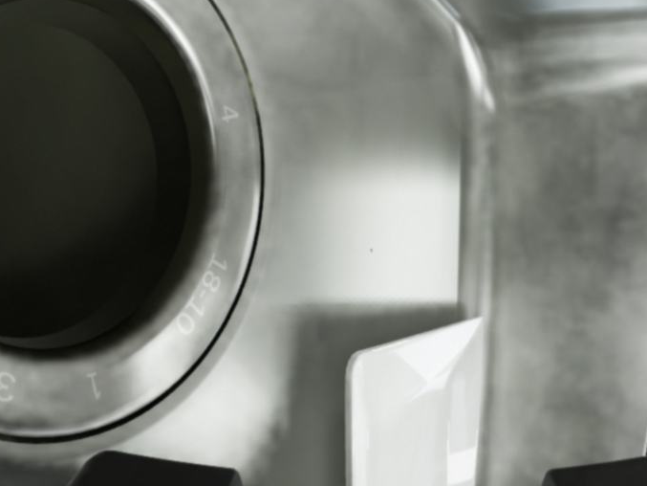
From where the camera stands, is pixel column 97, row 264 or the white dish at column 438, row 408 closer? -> pixel column 97, row 264
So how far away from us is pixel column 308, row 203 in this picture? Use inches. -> 6.0
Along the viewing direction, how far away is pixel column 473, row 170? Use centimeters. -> 28.7
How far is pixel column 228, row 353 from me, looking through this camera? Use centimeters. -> 12.2
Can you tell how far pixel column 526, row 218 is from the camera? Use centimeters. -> 27.6
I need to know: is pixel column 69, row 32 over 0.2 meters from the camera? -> No.
